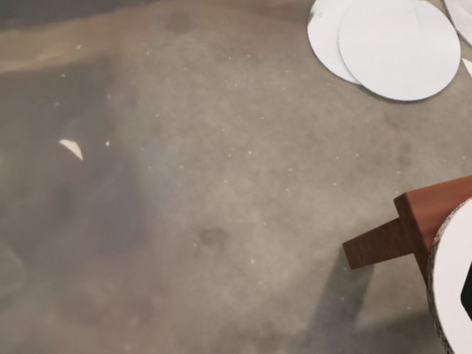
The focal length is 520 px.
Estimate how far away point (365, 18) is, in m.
0.89
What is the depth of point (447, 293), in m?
0.45
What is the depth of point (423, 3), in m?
0.90
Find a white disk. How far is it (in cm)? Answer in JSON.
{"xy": [418, 48], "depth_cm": 87.4}
